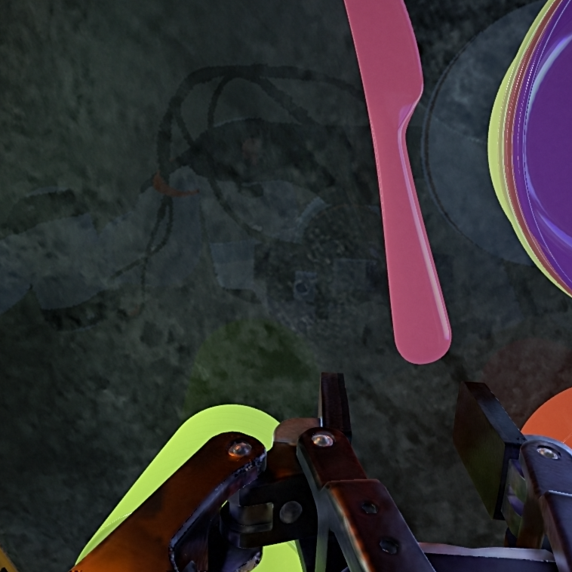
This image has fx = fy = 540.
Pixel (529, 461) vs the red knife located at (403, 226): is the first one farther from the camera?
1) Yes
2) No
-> 2
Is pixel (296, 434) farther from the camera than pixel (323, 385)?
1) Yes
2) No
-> 2
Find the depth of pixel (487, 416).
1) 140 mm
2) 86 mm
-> 1
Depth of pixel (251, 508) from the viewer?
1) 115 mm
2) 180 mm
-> 1
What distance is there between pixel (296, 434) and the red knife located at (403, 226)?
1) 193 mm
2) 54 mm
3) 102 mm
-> 3
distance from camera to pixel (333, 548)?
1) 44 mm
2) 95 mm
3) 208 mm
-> 2
